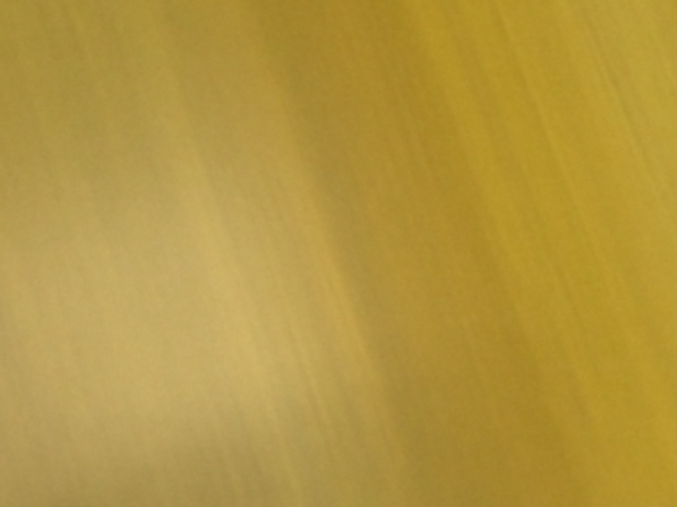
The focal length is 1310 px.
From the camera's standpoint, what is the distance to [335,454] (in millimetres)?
224

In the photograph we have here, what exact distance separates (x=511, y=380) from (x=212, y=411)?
0.181ft

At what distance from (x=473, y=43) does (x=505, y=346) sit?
60 mm

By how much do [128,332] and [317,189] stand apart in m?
0.043

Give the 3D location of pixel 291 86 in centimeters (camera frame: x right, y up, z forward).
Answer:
(-0.9, 3.0, 23.9)

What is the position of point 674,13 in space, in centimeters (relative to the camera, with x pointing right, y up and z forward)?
(7.1, 5.1, 26.9)

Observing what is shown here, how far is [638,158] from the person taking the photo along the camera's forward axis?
0.257 m

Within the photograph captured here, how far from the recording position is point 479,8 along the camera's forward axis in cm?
25.5

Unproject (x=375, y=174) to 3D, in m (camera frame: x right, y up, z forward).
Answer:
(0.007, 0.014, 0.240)

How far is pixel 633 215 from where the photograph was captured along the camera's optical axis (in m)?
0.254

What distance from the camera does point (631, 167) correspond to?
0.841ft

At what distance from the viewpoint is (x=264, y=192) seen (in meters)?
0.233

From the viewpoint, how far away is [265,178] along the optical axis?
233 mm

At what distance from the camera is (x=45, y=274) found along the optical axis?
21.8cm

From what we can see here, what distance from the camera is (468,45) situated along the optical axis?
25.2 cm
